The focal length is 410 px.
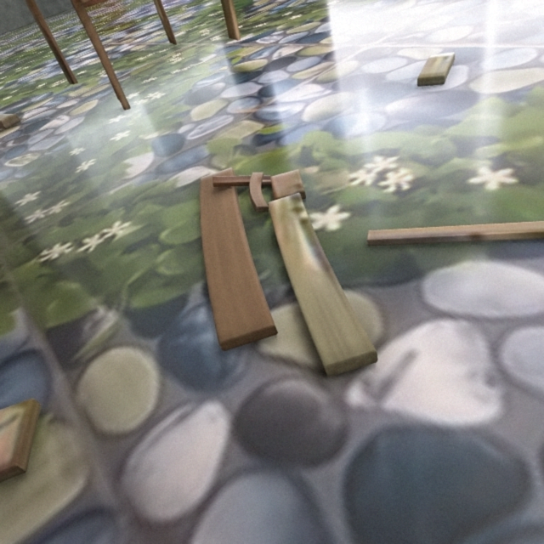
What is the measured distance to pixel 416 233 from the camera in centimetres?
19.2

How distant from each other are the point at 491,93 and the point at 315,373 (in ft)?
0.83

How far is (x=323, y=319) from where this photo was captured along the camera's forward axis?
6.39 inches

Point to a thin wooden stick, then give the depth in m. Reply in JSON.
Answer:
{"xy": [478, 230], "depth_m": 0.183}

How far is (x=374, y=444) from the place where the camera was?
13.0cm

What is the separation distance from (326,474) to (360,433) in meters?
0.02

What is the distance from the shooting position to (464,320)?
0.509 ft

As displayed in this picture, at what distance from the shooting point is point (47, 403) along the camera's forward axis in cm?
17.8

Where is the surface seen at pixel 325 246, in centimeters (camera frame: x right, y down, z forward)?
(2.7, -1.3, 20.9)

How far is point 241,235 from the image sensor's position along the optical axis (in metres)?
0.22

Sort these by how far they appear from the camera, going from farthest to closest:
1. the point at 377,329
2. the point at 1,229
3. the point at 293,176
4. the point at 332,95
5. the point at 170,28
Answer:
1. the point at 170,28
2. the point at 332,95
3. the point at 1,229
4. the point at 293,176
5. the point at 377,329

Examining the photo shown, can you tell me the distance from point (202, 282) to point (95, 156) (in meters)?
0.27

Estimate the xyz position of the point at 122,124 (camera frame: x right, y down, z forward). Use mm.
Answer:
(-169, -168, 463)

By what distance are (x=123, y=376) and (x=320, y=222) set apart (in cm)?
12.7

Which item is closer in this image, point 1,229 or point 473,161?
point 473,161

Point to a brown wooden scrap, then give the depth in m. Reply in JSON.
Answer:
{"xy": [240, 294], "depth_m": 0.187}

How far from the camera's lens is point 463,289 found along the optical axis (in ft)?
0.55

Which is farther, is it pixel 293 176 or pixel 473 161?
pixel 293 176

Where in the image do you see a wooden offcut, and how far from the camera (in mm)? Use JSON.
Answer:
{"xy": [345, 342], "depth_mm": 151}

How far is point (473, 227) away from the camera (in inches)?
7.29
